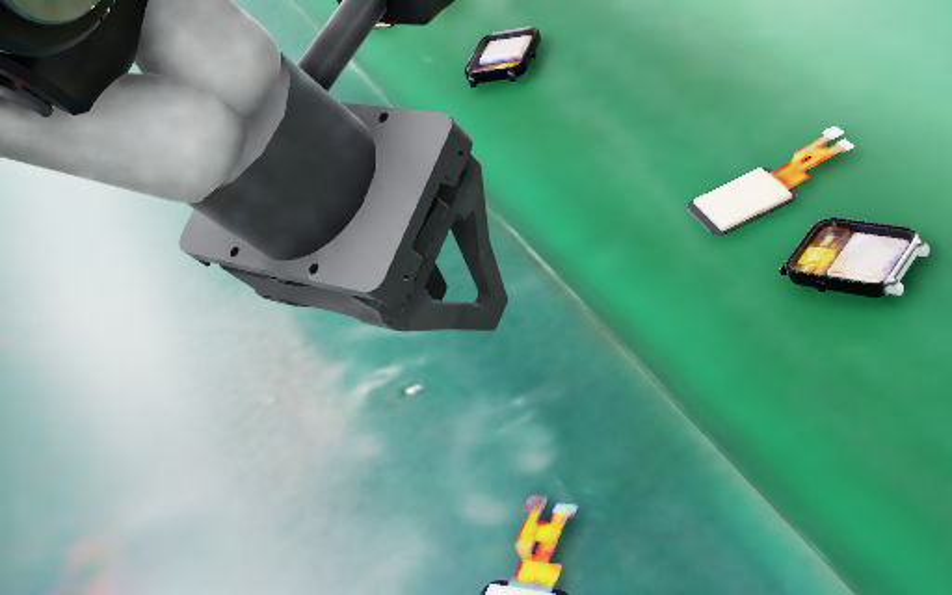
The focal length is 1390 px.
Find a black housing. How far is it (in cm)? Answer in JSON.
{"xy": [872, 246], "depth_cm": 55.8}
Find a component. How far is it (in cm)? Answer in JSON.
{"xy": [532, 569], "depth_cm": 48.6}
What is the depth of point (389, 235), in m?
0.440
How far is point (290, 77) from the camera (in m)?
0.428
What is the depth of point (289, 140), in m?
0.425
